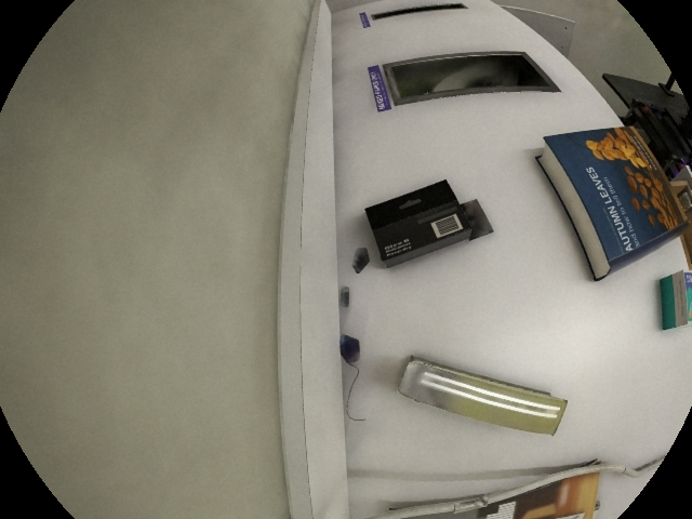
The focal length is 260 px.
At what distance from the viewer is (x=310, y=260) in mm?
256

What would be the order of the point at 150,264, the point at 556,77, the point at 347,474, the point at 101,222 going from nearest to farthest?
the point at 101,222
the point at 150,264
the point at 347,474
the point at 556,77

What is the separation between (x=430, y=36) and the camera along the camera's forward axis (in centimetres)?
44.8

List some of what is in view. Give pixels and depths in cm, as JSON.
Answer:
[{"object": "cord", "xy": [436, 509], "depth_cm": 14.0}, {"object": "hardcover book", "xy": [620, 182], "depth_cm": 19.2}, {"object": "stapler", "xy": [522, 403], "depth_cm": 17.1}]

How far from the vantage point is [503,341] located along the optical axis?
24.0 centimetres

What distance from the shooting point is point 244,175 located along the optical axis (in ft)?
0.668

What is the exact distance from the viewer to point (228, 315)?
165 mm

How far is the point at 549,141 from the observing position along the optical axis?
24.1cm

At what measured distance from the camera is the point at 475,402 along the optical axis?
0.187 m

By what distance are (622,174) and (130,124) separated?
1.660ft

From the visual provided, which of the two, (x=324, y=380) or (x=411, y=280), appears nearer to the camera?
(x=324, y=380)

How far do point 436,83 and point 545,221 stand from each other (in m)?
0.414

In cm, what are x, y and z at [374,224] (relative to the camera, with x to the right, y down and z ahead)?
(3.4, -4.1, 30.0)

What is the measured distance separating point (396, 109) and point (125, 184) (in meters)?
0.418

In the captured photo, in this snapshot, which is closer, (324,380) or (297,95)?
(324,380)

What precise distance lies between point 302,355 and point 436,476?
21.8 centimetres

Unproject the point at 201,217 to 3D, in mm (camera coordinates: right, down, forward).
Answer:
(-96, -28, 152)

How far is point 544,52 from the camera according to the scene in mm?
336
